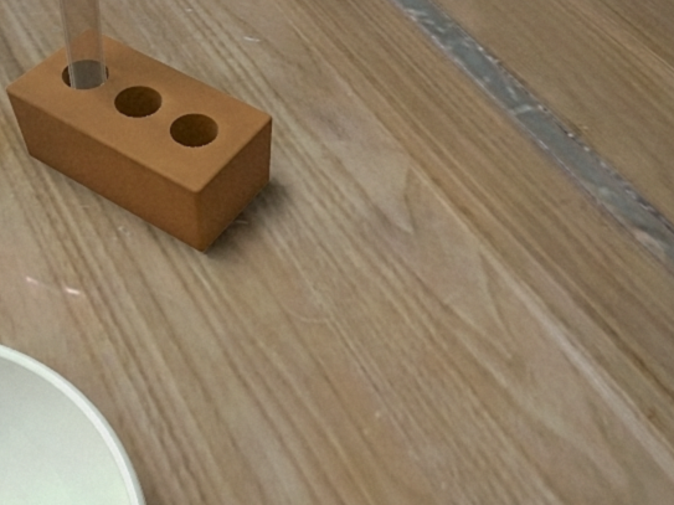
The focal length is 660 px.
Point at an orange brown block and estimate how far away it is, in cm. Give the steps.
Pixel: (170, 144)
Edge pixels: (31, 68), (255, 195)
Size in the image = √((255 − 31)² + (195 − 68)²) = 257 px
Actual size ≈ 10.8 cm
Distance from the camera = focal length × actual size / size in the image = 660 × 10.8 / 257 = 27.7 cm
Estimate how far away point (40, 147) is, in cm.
29.3
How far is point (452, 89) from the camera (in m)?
0.349
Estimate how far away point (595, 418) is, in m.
0.249
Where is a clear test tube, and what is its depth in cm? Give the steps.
Pixel: (86, 13)
Edge pixels: (60, 20), (100, 15)
Size in the image = √((100 − 60)² + (20 − 15)²) = 40 px
Actual size ≈ 1.5 cm
Distance from the camera = focal length × actual size / size in the image = 660 × 1.5 / 40 = 24.8 cm
